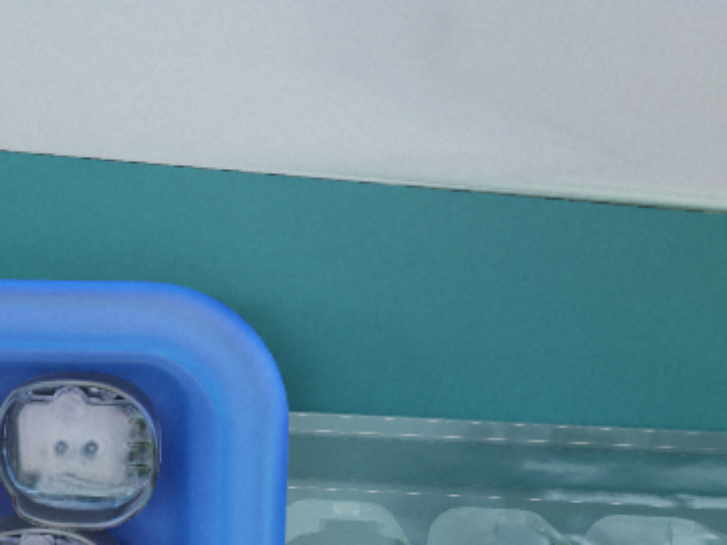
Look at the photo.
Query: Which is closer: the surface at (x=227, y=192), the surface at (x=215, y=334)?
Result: Going with the surface at (x=215, y=334).
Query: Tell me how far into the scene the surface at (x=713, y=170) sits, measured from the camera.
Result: Its depth is about 212 mm.
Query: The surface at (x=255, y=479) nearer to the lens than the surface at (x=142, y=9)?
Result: Yes
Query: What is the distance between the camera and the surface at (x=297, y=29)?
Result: 201 mm or so.
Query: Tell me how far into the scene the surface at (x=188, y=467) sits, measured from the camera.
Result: Roughly 175 mm.
